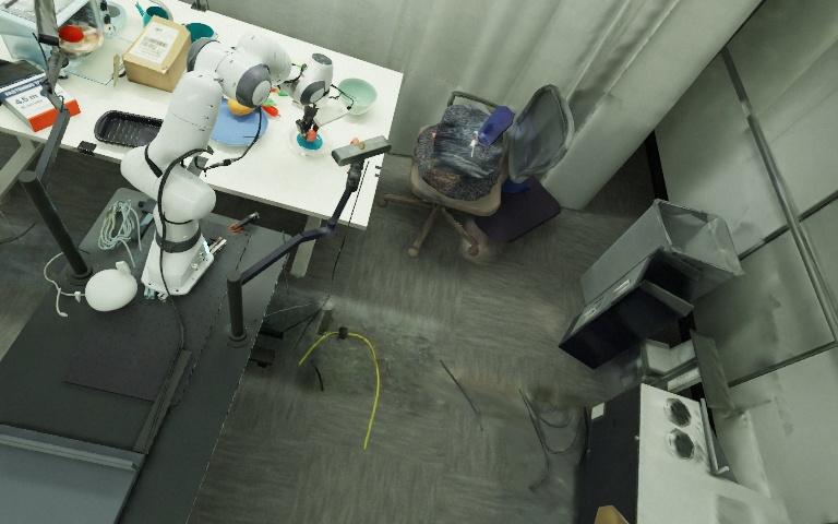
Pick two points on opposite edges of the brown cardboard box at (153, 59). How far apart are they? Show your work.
Physical size ~ 28.1 cm
Endpoints: (145, 86), (167, 19)
Size in the image = sqrt((167 - 145)**2 + (86 - 19)**2) = 71 px
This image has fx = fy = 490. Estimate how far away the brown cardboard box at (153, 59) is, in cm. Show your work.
Distance = focal length * physical size / size in the image = 490 * 28.1 / 71 = 193.9 cm
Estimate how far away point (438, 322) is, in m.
2.564
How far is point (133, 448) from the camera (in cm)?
126.9
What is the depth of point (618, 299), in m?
2.241
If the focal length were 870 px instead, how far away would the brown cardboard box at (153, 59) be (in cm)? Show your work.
Distance = focal length * physical size / size in the image = 870 * 28.1 / 71 = 344.3 cm
